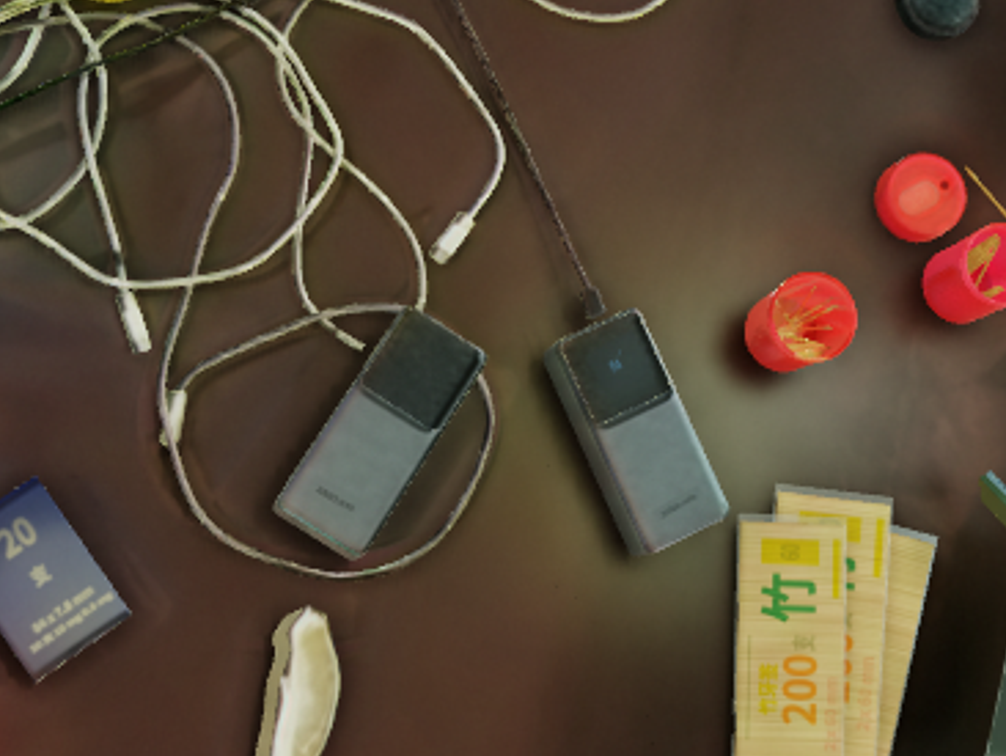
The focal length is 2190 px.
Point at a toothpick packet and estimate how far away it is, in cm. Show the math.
Position in the image: (790, 735)
Edge pixels: (734, 677), (846, 679)
Size in the image = sqrt((846 - 734)**2 + (679 - 677)**2) = 112 px
Real size ~ 6.4 cm
Distance from the camera = focal length * real size / size in the image = 2190 * 6.4 / 112 = 125.1 cm
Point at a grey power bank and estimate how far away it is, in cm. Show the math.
Position in the image: (647, 463)
Edge pixels: (587, 327), (683, 538)
Size in the image = sqrt((683 - 587)**2 + (538 - 327)**2) = 232 px
Real size ~ 12.6 cm
Distance from the camera = focal length * real size / size in the image = 2190 * 12.6 / 232 = 118.9 cm
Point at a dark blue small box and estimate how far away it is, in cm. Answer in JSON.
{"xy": [59, 581], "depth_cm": 113.4}
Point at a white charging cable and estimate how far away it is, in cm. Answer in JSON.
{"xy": [441, 254], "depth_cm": 124.6}
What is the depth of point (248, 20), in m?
1.257
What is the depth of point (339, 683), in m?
1.171
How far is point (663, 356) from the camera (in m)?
1.270
